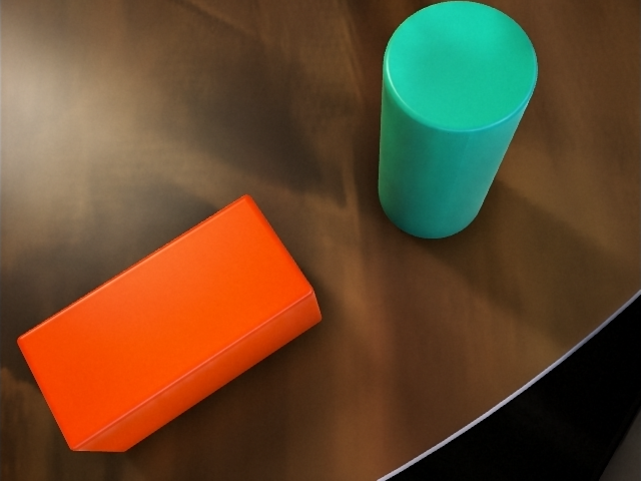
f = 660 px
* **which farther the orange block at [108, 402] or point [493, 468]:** Point [493, 468]
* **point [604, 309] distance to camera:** 16.9 cm
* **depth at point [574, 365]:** 115.0 cm
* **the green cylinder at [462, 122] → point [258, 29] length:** 10.3 cm
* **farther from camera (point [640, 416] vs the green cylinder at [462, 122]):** Point [640, 416]
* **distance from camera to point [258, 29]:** 20.2 cm
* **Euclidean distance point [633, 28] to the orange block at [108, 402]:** 17.5 cm
